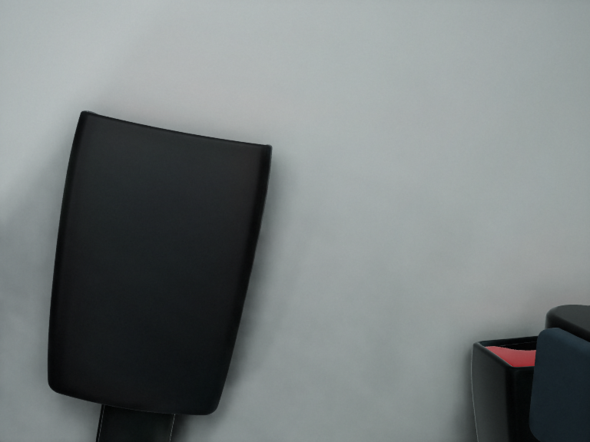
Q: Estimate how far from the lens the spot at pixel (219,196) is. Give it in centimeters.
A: 17.5 cm
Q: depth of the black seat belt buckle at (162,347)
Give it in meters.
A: 0.178 m
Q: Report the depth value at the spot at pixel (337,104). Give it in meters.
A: 0.210 m
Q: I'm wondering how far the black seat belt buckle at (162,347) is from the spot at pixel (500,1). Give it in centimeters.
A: 14.2 cm
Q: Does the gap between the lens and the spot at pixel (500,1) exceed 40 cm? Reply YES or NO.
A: NO
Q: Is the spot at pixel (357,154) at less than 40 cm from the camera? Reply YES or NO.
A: YES
